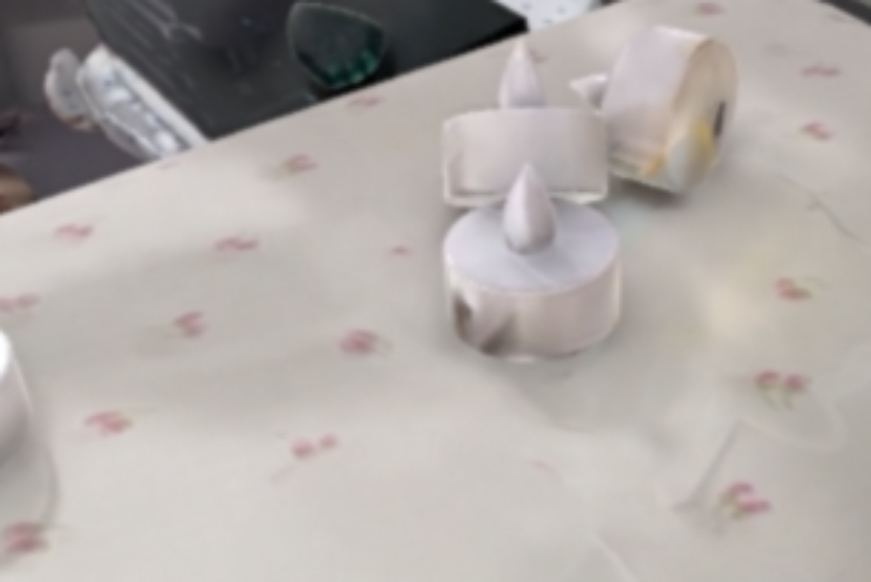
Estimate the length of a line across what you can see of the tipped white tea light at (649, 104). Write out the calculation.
Actual size ≈ 4.0 cm
Edge pixels: (570, 87), (732, 122)
Size in the image = √((732 − 570)² + (122 − 87)²) = 166 px
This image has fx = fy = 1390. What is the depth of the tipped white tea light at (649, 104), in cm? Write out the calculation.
Distance = focal length × actual size / size in the image = 1390 × 4.0 / 166 = 33.5 cm
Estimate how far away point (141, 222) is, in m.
0.34
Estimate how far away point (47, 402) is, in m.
0.29
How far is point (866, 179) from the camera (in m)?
0.33
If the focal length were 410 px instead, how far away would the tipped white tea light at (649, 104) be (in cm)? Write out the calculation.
Distance = focal length × actual size / size in the image = 410 × 4.0 / 166 = 9.9 cm
